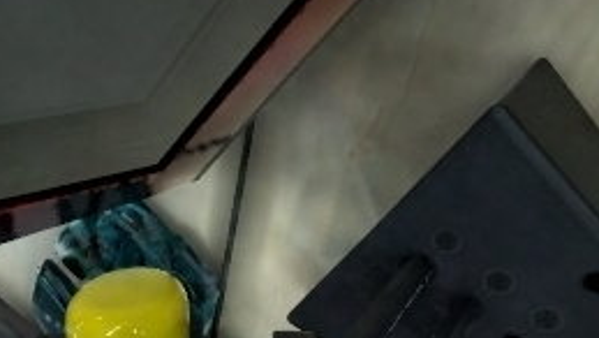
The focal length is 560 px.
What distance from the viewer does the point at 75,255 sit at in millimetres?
355

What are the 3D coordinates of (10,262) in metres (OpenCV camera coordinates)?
(-0.250, 0.081, 0.450)

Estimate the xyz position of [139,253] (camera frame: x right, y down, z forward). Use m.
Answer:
(-0.100, 0.053, 0.338)

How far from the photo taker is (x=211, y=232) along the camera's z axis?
334 millimetres

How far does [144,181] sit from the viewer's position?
0.784 feet

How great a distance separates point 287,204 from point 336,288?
0.071 metres

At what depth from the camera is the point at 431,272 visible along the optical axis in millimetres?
229

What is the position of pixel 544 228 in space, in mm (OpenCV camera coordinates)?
(81, 21, 210)

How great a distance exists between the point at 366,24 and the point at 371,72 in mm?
21

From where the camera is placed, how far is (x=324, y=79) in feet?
0.922

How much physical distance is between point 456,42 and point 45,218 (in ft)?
0.592

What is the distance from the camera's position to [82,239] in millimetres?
361

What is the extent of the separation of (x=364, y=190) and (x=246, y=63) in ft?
0.327

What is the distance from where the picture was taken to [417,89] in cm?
26.2

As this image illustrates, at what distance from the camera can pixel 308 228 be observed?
0.302m

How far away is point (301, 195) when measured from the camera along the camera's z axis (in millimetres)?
300

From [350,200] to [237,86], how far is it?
9.6 centimetres

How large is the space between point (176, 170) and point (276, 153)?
6.4 centimetres
